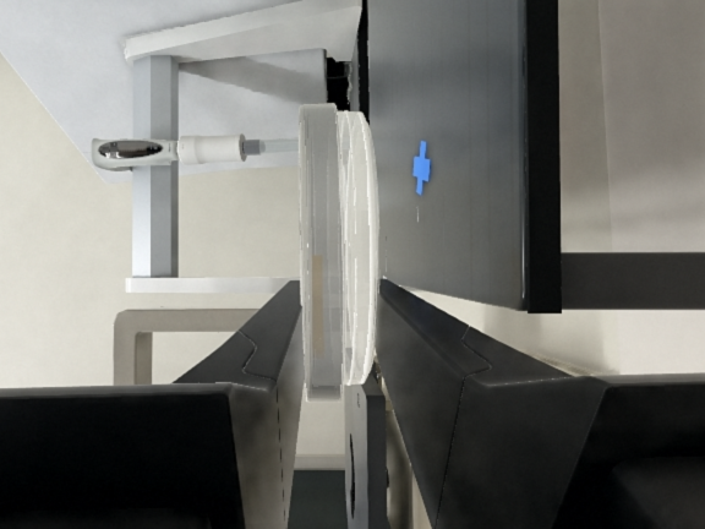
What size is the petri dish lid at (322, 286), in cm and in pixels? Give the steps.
Real size ≈ 7.7 cm
Opposite edges: (322, 104), (322, 402)
Size in the image = 402 - 104 = 298 px
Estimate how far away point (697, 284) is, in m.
0.09
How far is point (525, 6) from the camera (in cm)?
9.4
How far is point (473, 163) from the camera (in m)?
0.12
